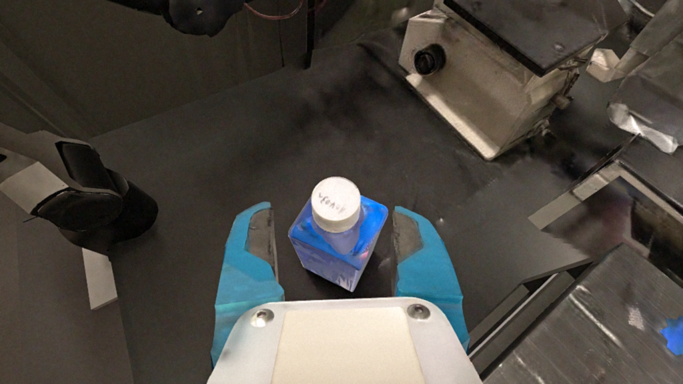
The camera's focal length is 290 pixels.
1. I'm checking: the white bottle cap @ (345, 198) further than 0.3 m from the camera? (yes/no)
No.
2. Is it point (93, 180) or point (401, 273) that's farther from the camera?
Point (93, 180).
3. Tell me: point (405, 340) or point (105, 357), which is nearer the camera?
Point (405, 340).
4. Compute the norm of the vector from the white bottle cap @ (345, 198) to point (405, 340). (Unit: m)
Roughly 0.173 m.
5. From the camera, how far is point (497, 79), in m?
Roughly 0.399 m.
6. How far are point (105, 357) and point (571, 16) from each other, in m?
Roughly 0.716 m.
